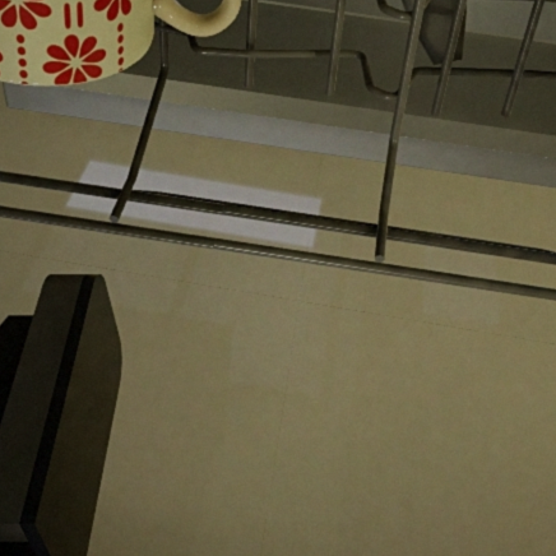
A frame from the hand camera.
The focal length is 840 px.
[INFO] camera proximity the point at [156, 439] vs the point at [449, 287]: The point at [449, 287].
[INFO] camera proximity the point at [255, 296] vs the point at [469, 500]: The point at [255, 296].
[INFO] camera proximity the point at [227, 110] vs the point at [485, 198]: The point at [227, 110].
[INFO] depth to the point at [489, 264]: 109.0 cm.
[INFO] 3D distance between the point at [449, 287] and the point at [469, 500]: 51.1 cm.
